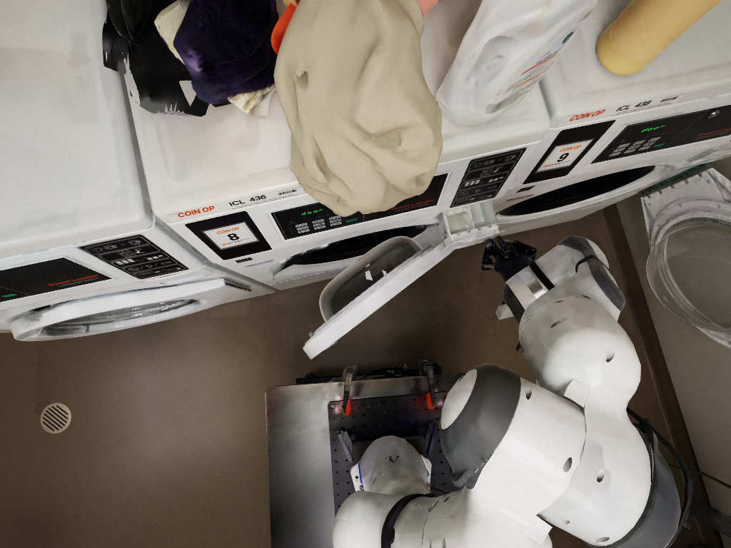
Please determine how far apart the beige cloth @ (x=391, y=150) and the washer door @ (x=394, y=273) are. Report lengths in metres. 0.476 meters.
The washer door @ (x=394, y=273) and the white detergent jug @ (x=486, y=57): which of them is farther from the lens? The washer door.
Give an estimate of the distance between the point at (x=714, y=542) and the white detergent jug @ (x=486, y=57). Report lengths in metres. 2.227 meters.
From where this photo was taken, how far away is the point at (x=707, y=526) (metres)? 1.674 meters.
